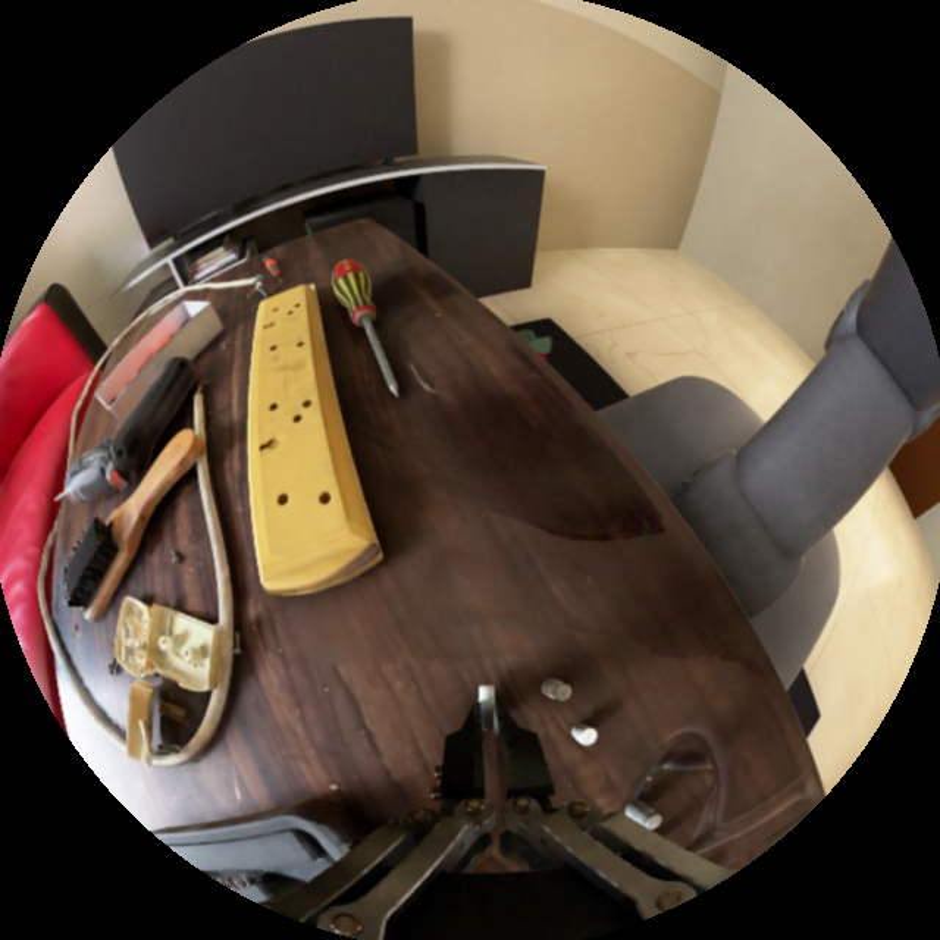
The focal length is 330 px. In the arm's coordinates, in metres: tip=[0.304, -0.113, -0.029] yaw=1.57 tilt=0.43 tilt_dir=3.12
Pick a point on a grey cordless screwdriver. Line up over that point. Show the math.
Grey cordless screwdriver: at (119, 463)
Where the gripper would land: (485, 701)
Offset right in the image: about -0.267 m
Offset up in the image: about 0.106 m
Image right, in the arm's axes = (cos(yaw), sin(yaw)) = (cos(1.57), sin(1.57)) = (0.001, 1.000)
Image up, in the arm's axes = (-sin(yaw), cos(yaw)) = (-1.000, 0.001)
Move = offset right * image right + offset up * image up = -0.267 * (0.001, 1.000) + 0.106 * (-1.000, 0.001) = (-0.106, -0.267) m
New position = tip + move = (0.304, -0.113) + (-0.106, -0.267) = (0.198, -0.380) m
Distance to move = sqrt((-0.106)^2 + (-0.267)^2) = 0.287 m
Lined up already (within 0.02 m)? 0.287 >= 0.02, so no
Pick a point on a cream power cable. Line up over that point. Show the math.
Cream power cable: at (226, 617)
Where the gripper would land: (485, 701)
Offset right in the image: about -0.134 m
Offset up in the image: about 0.025 m
Image right, in the arm's axes = (cos(yaw), sin(yaw)) = (cos(1.57), sin(1.57)) = (0.001, 1.000)
Image up, in the arm's axes = (-sin(yaw), cos(yaw)) = (-1.000, 0.001)
Move = offset right * image right + offset up * image up = -0.134 * (0.001, 1.000) + 0.025 * (-1.000, 0.001) = (-0.025, -0.134) m
New position = tip + move = (0.304, -0.113) + (-0.025, -0.134) = (0.279, -0.247) m
Distance to move = sqrt((-0.025)^2 + (-0.134)^2) = 0.136 m
Lined up already (within 0.02 m)? 0.136 >= 0.02, so no
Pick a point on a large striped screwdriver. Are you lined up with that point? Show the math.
Large striped screwdriver: at (350, 279)
Where the gripper would land: (485, 701)
Offset right in the image: about -0.112 m
Offset up in the image: about 0.296 m
Image right, in the arm's axes = (cos(yaw), sin(yaw)) = (cos(1.57), sin(1.57)) = (0.001, 1.000)
Image up, in the arm's axes = (-sin(yaw), cos(yaw)) = (-1.000, 0.001)
Move = offset right * image right + offset up * image up = -0.112 * (0.001, 1.000) + 0.296 * (-1.000, 0.001) = (-0.296, -0.112) m
New position = tip + move = (0.304, -0.113) + (-0.296, -0.112) = (0.008, -0.225) m
Distance to move = sqrt((-0.296)^2 + (-0.112)^2) = 0.316 m
Lined up (within 0.02 m)? 0.316 >= 0.02, so no
